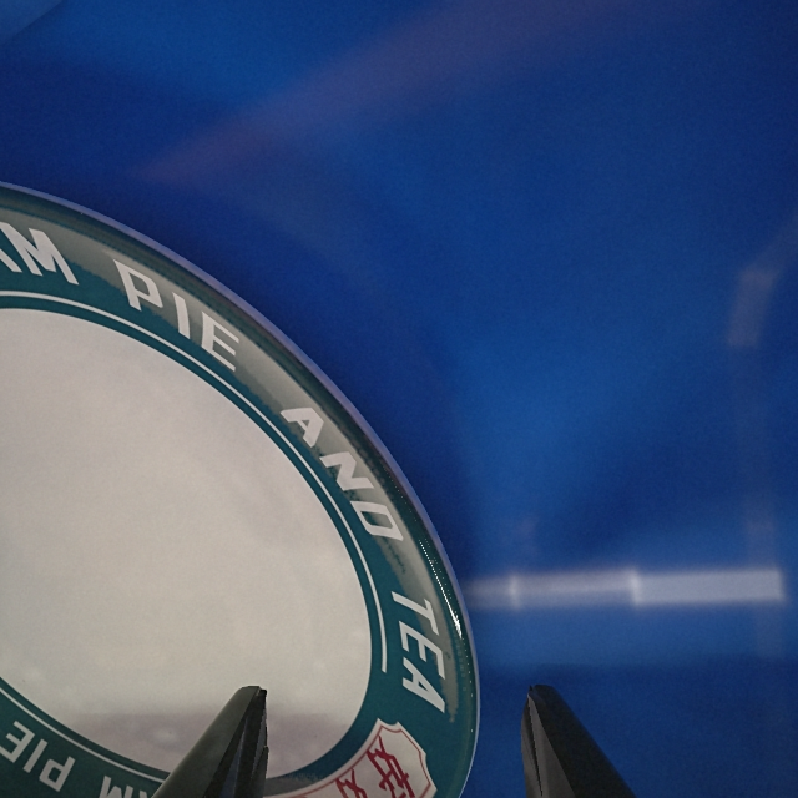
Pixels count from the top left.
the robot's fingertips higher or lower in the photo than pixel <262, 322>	lower
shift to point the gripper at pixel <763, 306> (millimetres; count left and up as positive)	-53, 67
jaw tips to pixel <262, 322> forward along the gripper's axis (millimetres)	11
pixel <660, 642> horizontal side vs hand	right
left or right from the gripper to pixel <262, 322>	left
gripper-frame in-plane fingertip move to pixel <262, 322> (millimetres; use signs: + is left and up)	18, 65
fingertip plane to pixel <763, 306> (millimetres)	13
